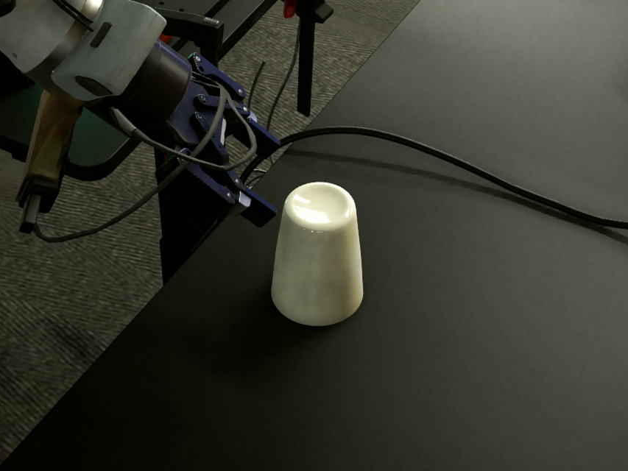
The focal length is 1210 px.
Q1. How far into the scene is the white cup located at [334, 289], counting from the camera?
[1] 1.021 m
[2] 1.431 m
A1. [1] 1.021 m

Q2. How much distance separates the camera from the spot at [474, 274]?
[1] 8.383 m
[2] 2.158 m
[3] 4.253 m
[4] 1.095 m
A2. [4] 1.095 m

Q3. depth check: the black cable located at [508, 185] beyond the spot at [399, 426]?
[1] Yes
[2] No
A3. [1] Yes

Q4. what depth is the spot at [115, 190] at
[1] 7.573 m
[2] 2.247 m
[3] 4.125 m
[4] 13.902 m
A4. [2] 2.247 m

